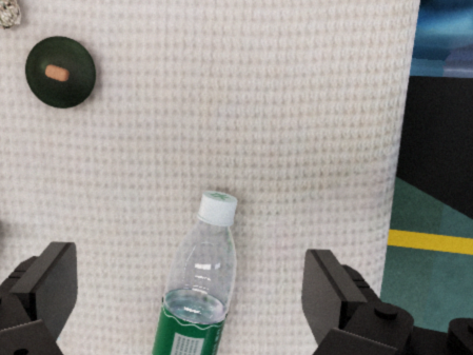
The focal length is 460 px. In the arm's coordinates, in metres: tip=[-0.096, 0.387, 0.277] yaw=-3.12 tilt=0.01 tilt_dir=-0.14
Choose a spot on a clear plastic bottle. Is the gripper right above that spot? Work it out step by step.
Clear plastic bottle: at (183, 349)
Going straight down, the gripper lands at: (197, 140)
Offset right in the picture ≈ -0.006 m
Offset up in the picture ≈ -0.177 m
Picture right, in the arm's axes = (cos(yaw), sin(yaw)) = (cos(-3.12), sin(-3.12)) = (-1.000, -0.022)
Picture up, in the arm's axes = (-sin(yaw), cos(yaw)) = (0.022, -1.000)
Move = offset right · picture right + offset up · picture up = -0.006 · (-1.000, -0.022) + (-0.177) · (0.022, -1.000) = (0.002, 0.177) m
New position = tip + move = (-0.096, 0.387) + (0.002, 0.177) = (-0.094, 0.564) m
Length of the move = √(0.002² + 0.177²) = 0.177 m
Lined up (within 0.02 m)? 0.177 ≥ 0.02, so no
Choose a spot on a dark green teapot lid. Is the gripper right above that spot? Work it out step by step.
Dark green teapot lid: at (59, 72)
Going straight down, the gripper lands at: (197, 140)
Offset right in the picture ≈ -0.118 m
Offset up in the picture ≈ 0.058 m
Picture right, in the arm's axes = (cos(yaw), sin(yaw)) = (cos(-3.12), sin(-3.12)) = (-1.000, -0.022)
Picture up, in the arm's axes = (-sin(yaw), cos(yaw)) = (0.022, -1.000)
Move = offset right · picture right + offset up · picture up = -0.118 · (-1.000, -0.022) + 0.058 · (0.022, -1.000) = (0.119, -0.055) m
New position = tip + move = (-0.096, 0.387) + (0.119, -0.055) = (0.023, 0.332) m
Length of the move = √(0.119² + (-0.055)²) = 0.131 m
Lined up (within 0.02 m)? 0.131 ≥ 0.02, so no
